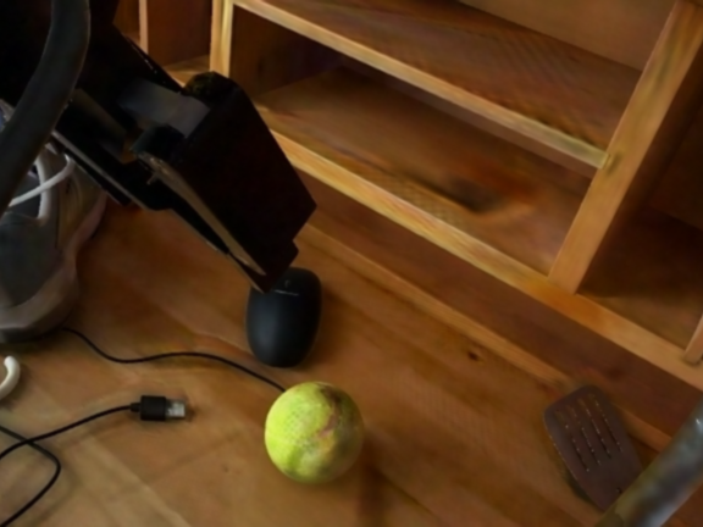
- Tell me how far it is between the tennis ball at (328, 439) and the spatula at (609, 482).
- About 20.6 cm.
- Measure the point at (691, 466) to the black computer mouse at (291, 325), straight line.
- About 36.9 cm.
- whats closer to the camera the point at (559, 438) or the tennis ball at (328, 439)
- The tennis ball at (328, 439).
